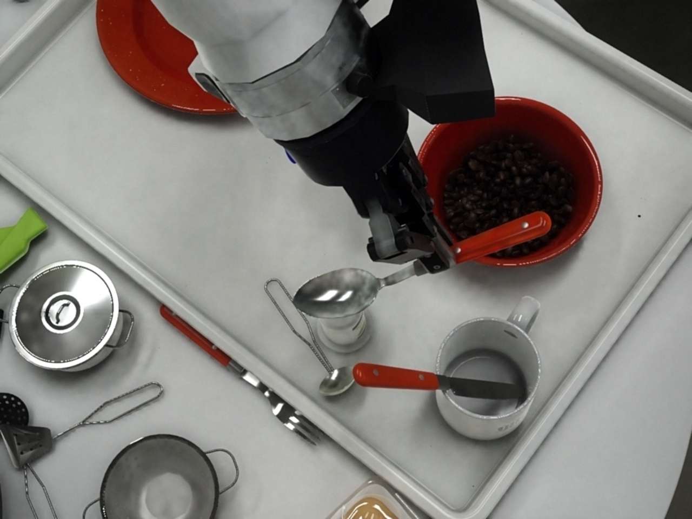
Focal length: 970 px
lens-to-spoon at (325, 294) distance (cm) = 72.0
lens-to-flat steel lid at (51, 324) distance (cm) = 85.7
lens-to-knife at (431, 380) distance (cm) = 72.7
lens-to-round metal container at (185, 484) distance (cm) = 83.4
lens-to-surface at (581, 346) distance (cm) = 84.6
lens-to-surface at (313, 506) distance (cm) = 82.5
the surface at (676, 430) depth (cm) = 82.0
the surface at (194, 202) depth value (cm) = 92.6
